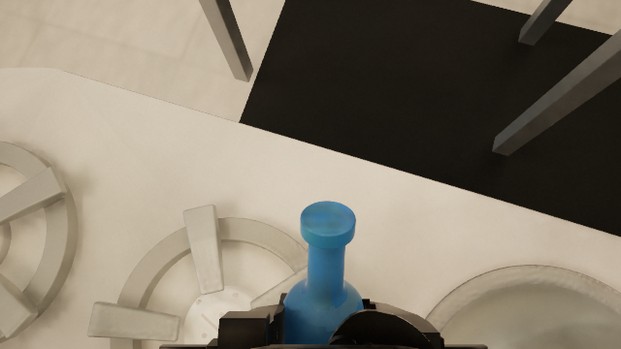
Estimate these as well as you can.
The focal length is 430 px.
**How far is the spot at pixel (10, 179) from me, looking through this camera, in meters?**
0.282

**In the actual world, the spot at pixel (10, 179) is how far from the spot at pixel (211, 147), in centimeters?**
13.2

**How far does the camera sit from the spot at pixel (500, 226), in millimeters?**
263

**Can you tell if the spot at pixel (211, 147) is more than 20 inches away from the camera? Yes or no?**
no

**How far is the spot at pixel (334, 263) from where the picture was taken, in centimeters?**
13.5

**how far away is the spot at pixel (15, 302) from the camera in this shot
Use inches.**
9.5

